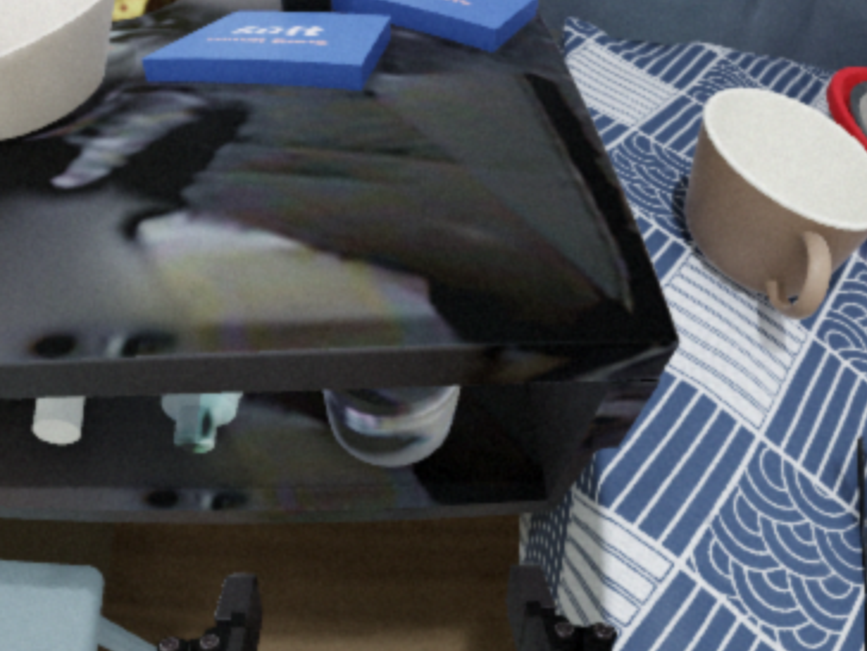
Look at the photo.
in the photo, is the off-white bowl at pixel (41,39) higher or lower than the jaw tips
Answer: In the photo, the off-white bowl at pixel (41,39) appears higher than the jaw tips.
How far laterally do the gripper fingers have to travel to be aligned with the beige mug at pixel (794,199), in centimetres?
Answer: I'd say 23.8 cm right.
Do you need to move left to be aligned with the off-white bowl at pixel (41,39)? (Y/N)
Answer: Y
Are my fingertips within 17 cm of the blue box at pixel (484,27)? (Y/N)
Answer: N
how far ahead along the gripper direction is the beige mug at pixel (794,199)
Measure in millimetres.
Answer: 180 mm from the fingertips.
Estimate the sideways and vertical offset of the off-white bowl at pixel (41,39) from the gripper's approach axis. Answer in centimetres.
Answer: The gripper should go 13.2 cm left and 16.3 cm up.
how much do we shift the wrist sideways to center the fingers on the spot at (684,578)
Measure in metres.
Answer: Just about 0.109 m right.
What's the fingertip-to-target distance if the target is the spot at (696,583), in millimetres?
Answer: Around 118 mm to the spot at (696,583).
